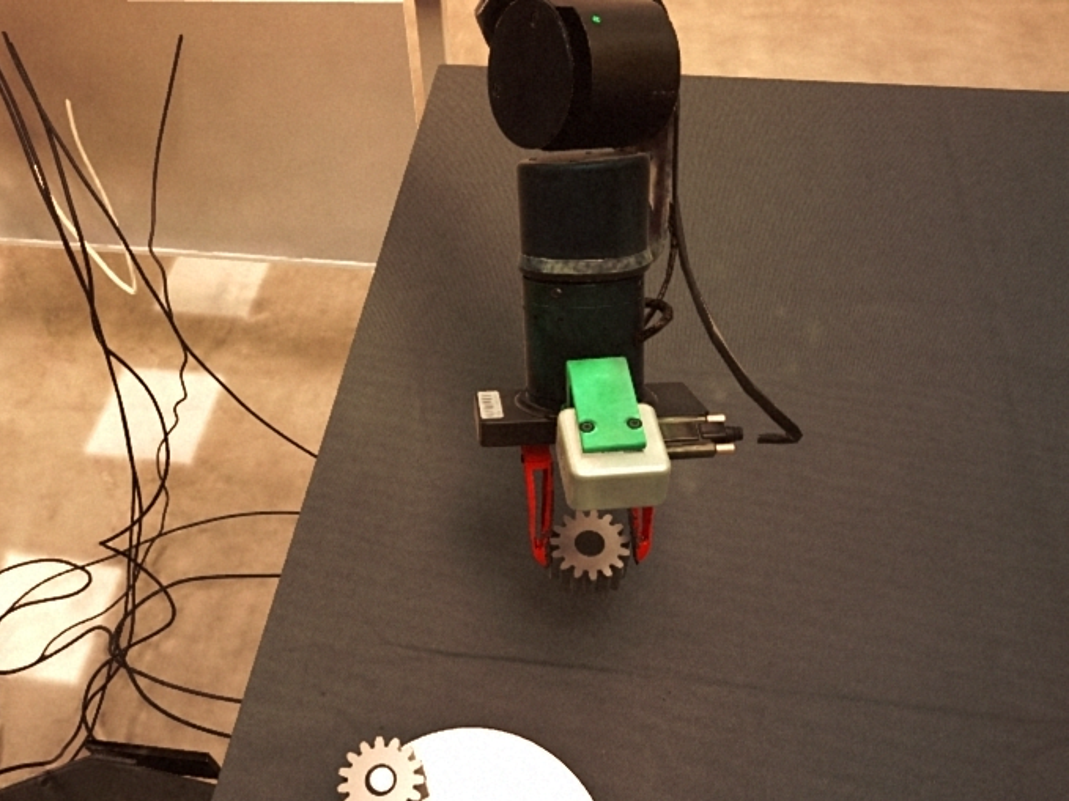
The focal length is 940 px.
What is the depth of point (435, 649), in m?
0.53
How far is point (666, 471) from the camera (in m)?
0.38
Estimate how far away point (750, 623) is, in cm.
52.4
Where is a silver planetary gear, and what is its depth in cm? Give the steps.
Pixel: (591, 568)
Endpoints: (589, 514), (589, 602)
Apparent span = 602 - 514 = 88 px
Physical span ≈ 4.6 cm
Distance = focal length * physical span / apparent span = 940 * 4.6 / 88 = 49.1 cm
